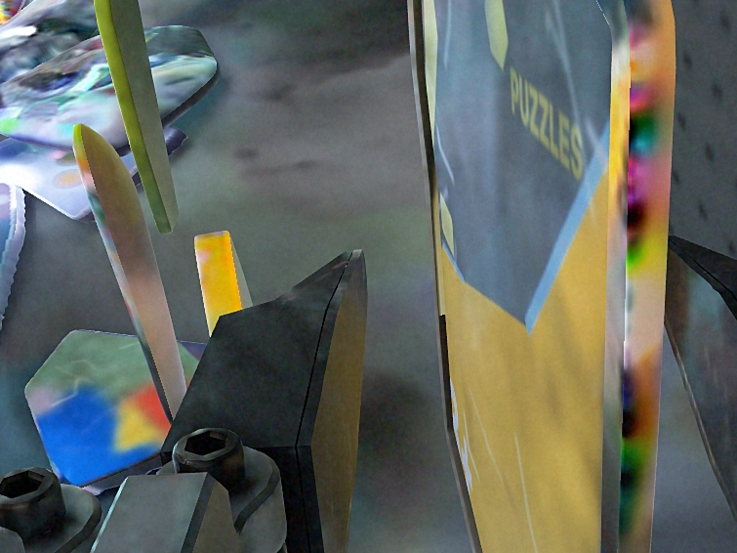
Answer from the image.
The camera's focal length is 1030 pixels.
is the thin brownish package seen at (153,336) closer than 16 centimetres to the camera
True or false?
false

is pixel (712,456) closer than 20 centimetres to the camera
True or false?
true

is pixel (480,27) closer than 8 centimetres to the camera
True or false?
false

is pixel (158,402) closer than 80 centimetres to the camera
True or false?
true

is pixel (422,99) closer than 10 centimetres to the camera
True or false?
false

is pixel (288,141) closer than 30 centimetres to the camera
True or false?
false

